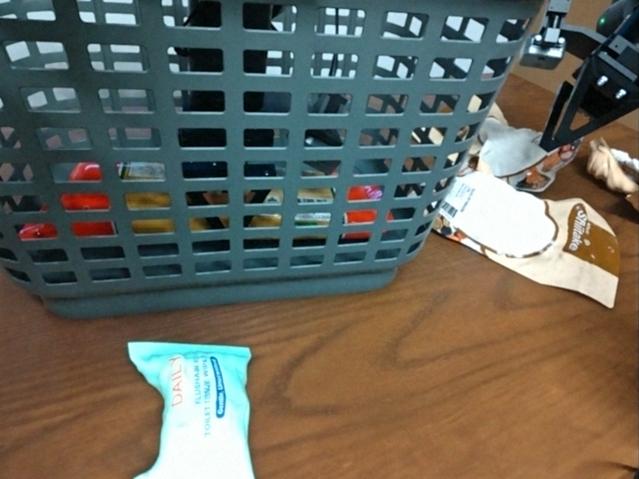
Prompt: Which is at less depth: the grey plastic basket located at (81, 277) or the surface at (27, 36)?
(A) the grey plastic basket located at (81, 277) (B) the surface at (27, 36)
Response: (B)

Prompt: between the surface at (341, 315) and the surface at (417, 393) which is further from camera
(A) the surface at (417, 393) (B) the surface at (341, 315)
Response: (B)

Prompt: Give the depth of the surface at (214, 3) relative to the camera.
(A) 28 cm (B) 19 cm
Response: (A)

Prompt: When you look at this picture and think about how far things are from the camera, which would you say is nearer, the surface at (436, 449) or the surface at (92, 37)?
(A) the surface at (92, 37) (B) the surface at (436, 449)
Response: (A)

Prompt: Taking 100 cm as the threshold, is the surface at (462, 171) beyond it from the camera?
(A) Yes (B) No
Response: (B)

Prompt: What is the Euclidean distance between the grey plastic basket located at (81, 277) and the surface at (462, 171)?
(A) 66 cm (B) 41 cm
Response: (B)

